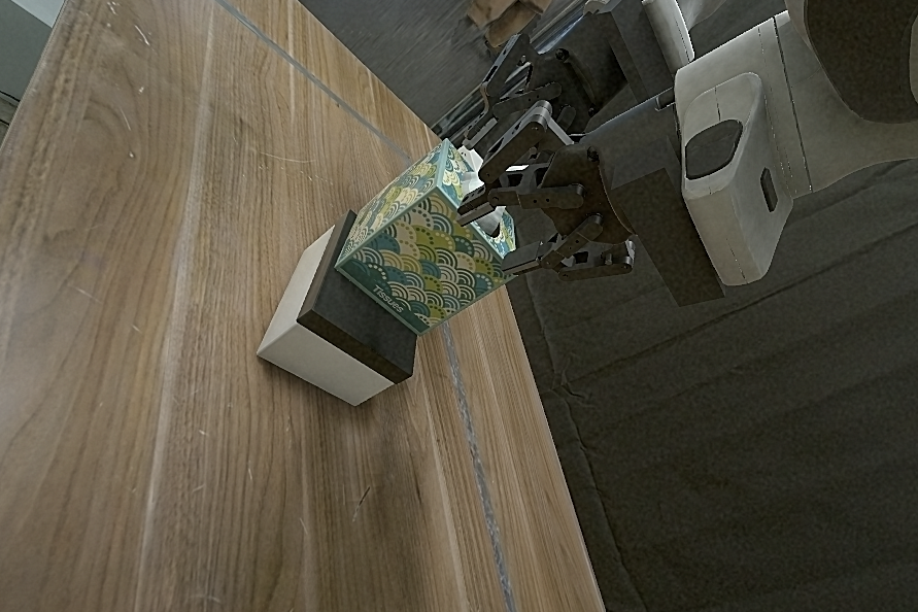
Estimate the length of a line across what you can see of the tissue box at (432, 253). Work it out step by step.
Actual size ~ 14.0 cm
Opposite edges: (381, 190), (472, 303)
Apparent size = sqrt((472 - 381)**2 + (303 - 190)**2) = 145 px
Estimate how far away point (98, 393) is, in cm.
27.6
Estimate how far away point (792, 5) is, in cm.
14.1
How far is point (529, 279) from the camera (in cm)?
94.6
